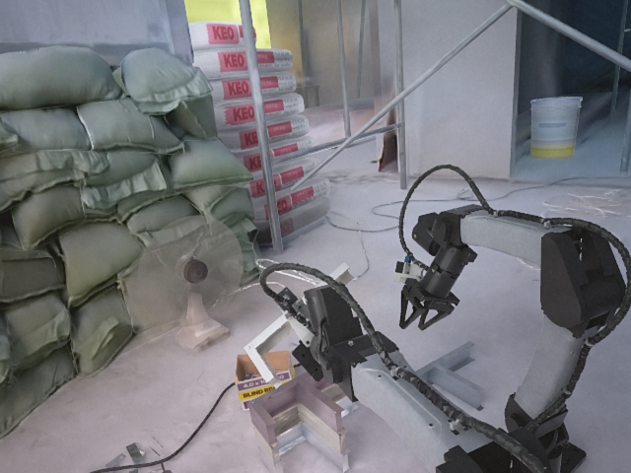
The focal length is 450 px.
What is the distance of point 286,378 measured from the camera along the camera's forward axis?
1.033m

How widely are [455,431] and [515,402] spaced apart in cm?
42.2

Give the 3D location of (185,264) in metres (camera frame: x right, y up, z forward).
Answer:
(-0.353, -0.077, 1.230)

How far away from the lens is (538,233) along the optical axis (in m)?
0.642

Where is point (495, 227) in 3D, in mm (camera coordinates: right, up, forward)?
(287, 15, 719)

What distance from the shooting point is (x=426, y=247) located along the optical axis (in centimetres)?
89.7

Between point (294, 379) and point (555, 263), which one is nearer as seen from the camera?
point (555, 263)

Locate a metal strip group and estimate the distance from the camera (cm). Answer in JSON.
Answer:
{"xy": [307, 395], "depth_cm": 86.6}

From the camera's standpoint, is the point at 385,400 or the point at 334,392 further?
the point at 334,392

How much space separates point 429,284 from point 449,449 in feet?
1.690

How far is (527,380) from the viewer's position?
0.724 meters

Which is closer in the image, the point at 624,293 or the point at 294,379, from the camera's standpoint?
the point at 624,293

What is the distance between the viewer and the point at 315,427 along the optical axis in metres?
0.879

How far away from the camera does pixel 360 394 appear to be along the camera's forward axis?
20.47 inches

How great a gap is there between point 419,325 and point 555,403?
0.996ft

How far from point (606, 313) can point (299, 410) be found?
0.579m

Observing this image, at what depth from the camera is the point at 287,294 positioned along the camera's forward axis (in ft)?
2.376

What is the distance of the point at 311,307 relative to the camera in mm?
631
